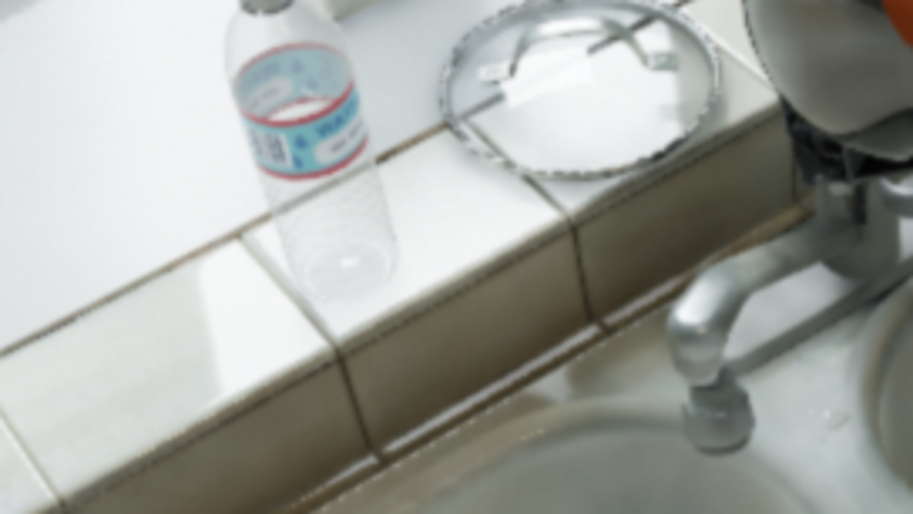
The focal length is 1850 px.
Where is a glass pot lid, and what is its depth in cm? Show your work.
Location: (572, 105)
Endpoints: (439, 85), (720, 85)
Size in the image = 720 − 439 = 281 px
Real size ≈ 16.9 cm
Depth = focal length × real size / size in the image = 1850 × 16.9 / 281 = 111.3 cm
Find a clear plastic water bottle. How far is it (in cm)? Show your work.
Location: (310, 102)
Endpoints: (255, 163), (369, 133)
Size in the image = √((369 − 255)² + (163 − 133)²) = 118 px
Real size ≈ 5.9 cm
Depth = focal length × real size / size in the image = 1850 × 5.9 / 118 = 92.5 cm
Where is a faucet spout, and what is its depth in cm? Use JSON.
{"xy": [709, 324], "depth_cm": 84.4}
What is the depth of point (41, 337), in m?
1.01
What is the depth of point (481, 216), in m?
1.05
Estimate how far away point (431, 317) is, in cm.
102.0
